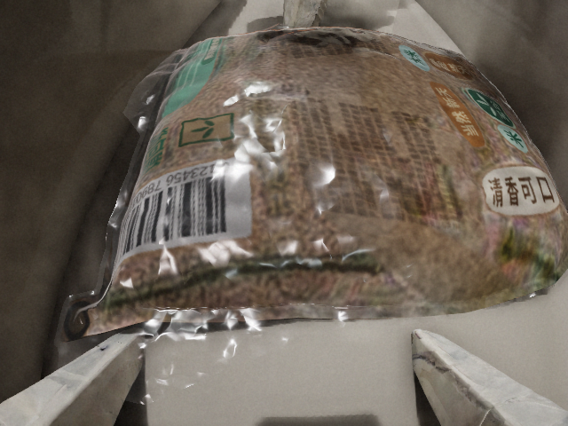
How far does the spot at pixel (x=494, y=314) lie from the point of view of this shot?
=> 3.7 inches.
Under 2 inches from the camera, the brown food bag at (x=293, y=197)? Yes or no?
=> No.
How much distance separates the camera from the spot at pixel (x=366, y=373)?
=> 3.4 inches.
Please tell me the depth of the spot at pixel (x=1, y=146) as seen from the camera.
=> 2.5 inches.
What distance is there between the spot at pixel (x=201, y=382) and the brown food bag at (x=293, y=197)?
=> 2.8 inches.
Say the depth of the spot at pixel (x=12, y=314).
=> 2.7 inches.
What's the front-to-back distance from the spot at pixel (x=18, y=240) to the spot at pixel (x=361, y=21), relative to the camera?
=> 6.3 inches.
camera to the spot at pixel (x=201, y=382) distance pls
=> 3.3 inches.
